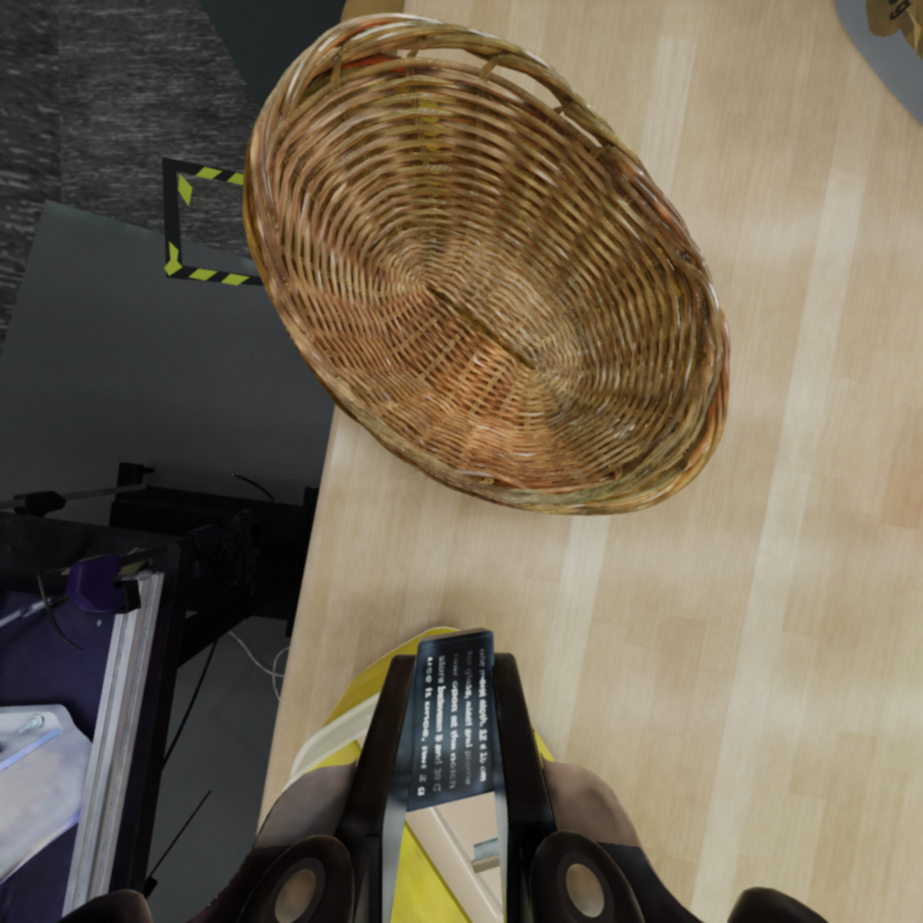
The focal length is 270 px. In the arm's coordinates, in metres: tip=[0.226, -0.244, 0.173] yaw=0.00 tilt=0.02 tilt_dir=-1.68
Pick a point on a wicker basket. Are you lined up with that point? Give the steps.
Wicker basket: pixel (346, 42)
Spot straight below the gripper: (458, 552)
Offset right in the image ≈ -0.044 m
Offset up in the image ≈ 0.235 m
Image right, in the arm's axes = (cos(yaw), sin(yaw)) = (cos(0.00), sin(0.00)) = (1.000, 0.000)
Image up, in the arm's axes = (-sin(yaw), cos(yaw)) = (0.000, 1.000)
Move = offset right × image right + offset up × image up = -0.044 × (1.000, 0.000) + 0.235 × (0.000, 1.000) = (-0.044, 0.235) m
Target = tip + move = (0.226, -0.244) + (-0.044, 0.235) = (0.182, -0.009) m
Length of the move = √((-0.044)² + 0.235²) = 0.239 m
Lined up (within 0.02 m)? 0.239 ≥ 0.02, so no
